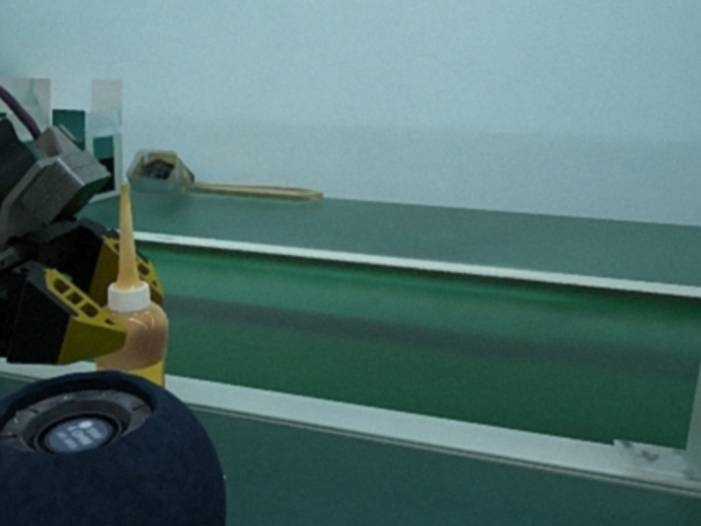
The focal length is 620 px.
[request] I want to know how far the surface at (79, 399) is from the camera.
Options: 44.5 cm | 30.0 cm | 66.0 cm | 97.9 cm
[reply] 30.0 cm
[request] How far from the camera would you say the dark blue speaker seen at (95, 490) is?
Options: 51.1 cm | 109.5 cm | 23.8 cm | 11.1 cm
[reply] 23.8 cm
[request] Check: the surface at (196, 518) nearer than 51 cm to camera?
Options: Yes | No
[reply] Yes
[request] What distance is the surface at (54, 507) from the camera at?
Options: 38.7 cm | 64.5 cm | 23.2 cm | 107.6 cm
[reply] 23.2 cm
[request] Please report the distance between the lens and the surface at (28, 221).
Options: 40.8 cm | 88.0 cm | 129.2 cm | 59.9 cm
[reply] 40.8 cm
